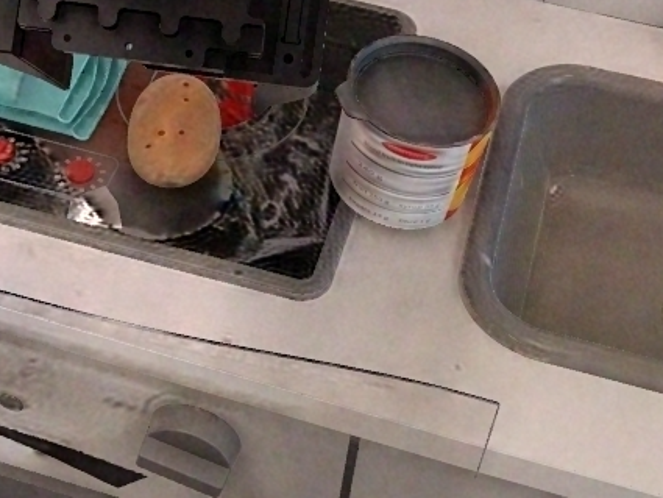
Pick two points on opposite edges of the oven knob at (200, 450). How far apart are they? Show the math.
Real span ≈ 4.0 cm
Endpoints: (146, 428), (233, 463)
Span in pixels = √((233 − 146)² + (463 − 428)²) = 94 px
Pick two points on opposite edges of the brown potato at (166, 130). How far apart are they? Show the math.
Real span ≈ 4.1 cm
Endpoints: (128, 130), (221, 130)
Span in pixels = 221 − 128 = 93 px
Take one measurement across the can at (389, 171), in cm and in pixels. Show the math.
Real span ≈ 6.1 cm
Endpoints: (330, 162), (469, 184)
Span in pixels = √((469 − 330)² + (184 − 162)²) = 141 px
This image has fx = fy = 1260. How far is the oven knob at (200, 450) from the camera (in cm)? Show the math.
Distance = focal length × real span / span in pixels = 1260 × 4.0 / 94 = 53.6 cm
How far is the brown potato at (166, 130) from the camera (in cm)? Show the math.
Distance = focal length × real span / span in pixels = 1260 × 4.1 / 93 = 55.5 cm
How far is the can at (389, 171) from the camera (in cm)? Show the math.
Distance = focal length × real span / span in pixels = 1260 × 6.1 / 141 = 54.5 cm
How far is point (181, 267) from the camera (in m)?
0.53
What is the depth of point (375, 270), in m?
0.53
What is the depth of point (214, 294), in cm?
52.0
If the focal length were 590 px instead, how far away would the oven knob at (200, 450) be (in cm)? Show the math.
Distance = focal length × real span / span in pixels = 590 × 4.0 / 94 = 25.1 cm
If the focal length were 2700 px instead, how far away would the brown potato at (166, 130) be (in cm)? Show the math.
Distance = focal length × real span / span in pixels = 2700 × 4.1 / 93 = 119.0 cm
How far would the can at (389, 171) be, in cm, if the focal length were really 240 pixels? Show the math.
Distance = focal length × real span / span in pixels = 240 × 6.1 / 141 = 10.4 cm
